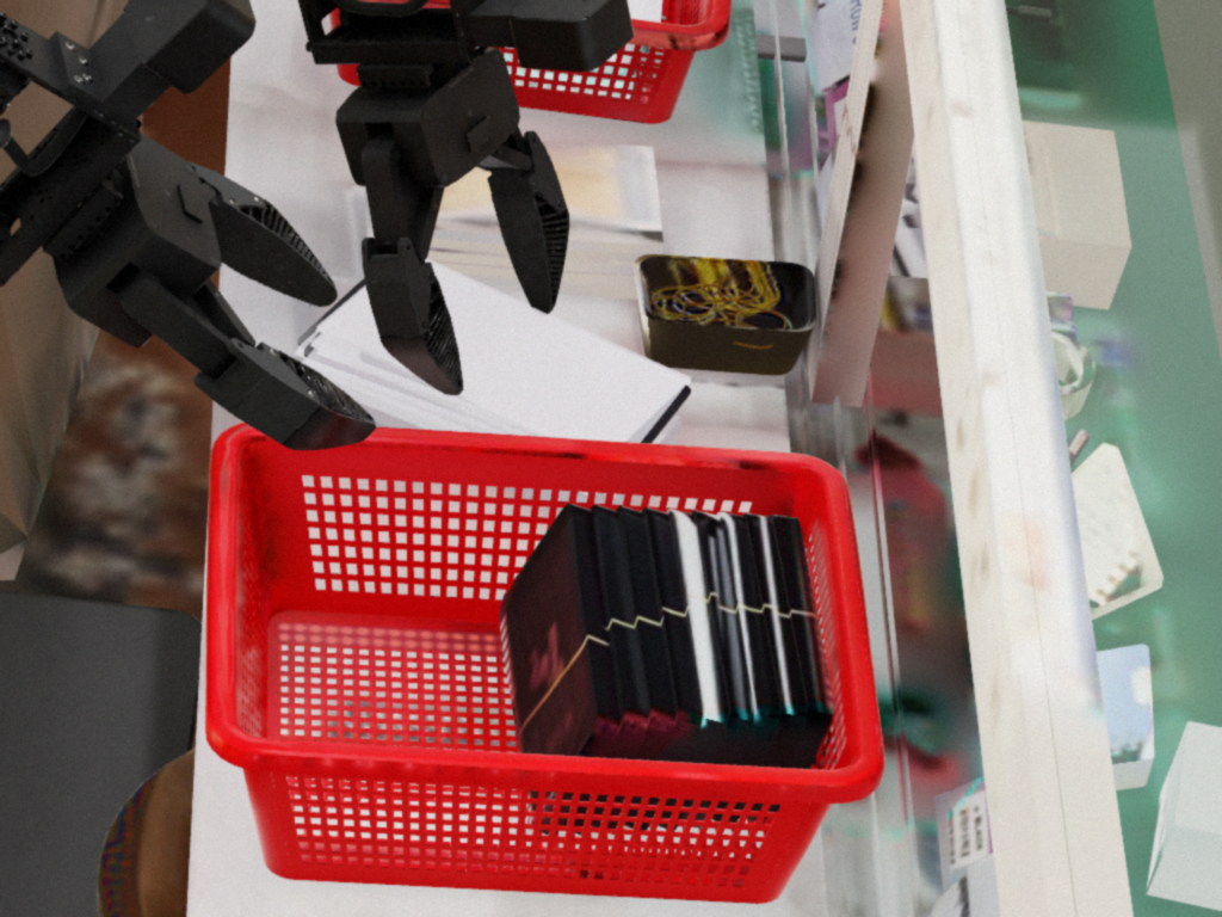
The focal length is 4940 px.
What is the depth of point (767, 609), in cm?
237.8
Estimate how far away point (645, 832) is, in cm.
229.6
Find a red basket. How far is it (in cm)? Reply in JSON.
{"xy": [251, 549], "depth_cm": 241.4}
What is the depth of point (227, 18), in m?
2.080
